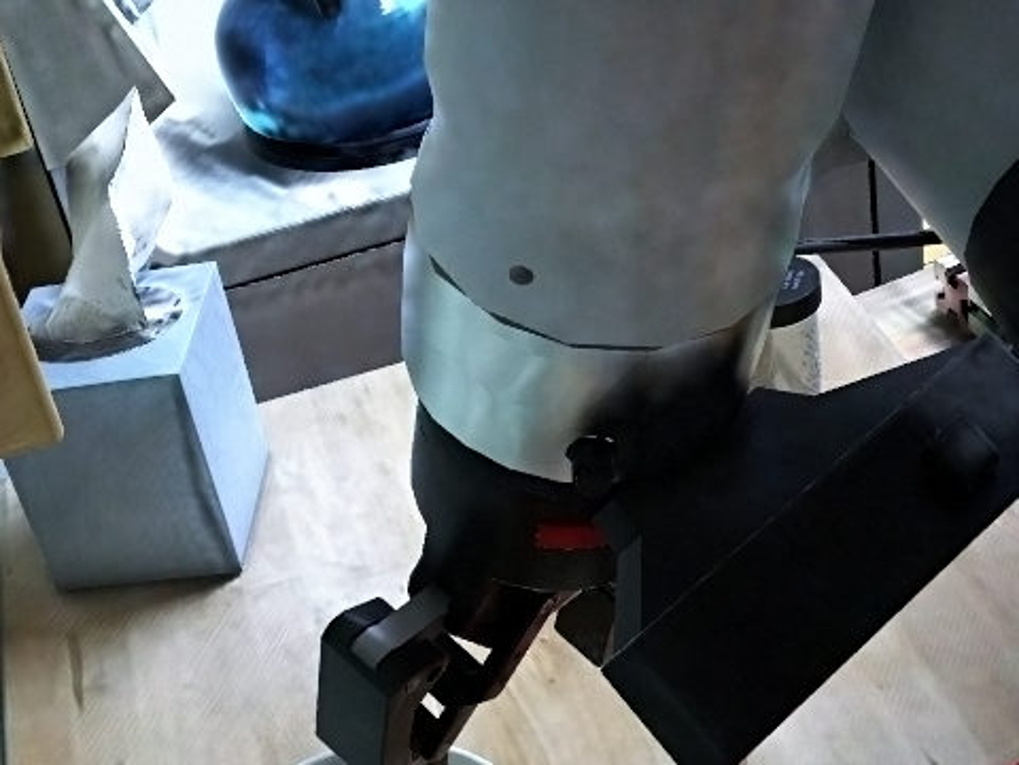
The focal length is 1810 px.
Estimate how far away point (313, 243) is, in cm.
130.6
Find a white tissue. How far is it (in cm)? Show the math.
Position in the image: (115, 185)
Opposite edges: (70, 211), (163, 222)
Size in pixels = sqrt((163 - 70)**2 + (222 - 211)**2) = 94 px
True size ~ 5.2 cm
Distance = focal length * true size / size in pixels = 1810 * 5.2 / 94 = 100.1 cm
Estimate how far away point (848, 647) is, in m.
0.41
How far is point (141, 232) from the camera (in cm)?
100.4
